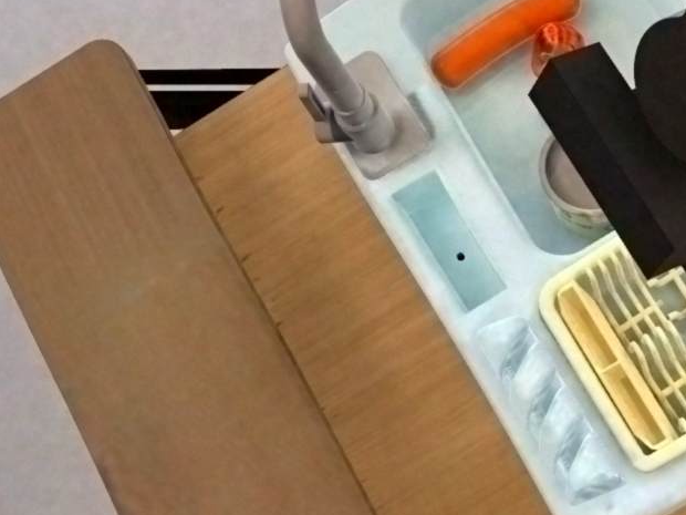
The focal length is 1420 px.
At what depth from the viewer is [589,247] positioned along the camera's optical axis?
2.792ft

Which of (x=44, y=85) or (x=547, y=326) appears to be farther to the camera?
(x=44, y=85)

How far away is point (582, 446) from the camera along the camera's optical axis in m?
0.800

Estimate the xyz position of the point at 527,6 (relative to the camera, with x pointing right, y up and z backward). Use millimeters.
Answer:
(122, 166, -936)

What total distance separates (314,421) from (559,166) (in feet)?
0.712

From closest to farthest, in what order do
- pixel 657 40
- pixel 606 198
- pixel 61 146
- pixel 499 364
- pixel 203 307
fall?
pixel 657 40
pixel 606 198
pixel 499 364
pixel 203 307
pixel 61 146

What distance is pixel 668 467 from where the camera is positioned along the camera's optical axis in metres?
0.801

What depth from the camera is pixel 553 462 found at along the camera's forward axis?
31.89 inches

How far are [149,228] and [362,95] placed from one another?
0.571ft

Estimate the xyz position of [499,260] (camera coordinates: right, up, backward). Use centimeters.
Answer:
(9.5, -0.2, -86.2)

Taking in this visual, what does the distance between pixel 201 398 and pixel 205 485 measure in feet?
0.176

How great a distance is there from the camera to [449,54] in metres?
0.941

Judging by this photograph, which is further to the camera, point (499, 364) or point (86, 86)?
point (86, 86)

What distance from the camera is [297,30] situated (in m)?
0.755

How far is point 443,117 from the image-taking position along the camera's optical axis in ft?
2.946

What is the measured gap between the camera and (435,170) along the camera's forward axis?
2.927ft

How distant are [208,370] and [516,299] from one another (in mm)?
194
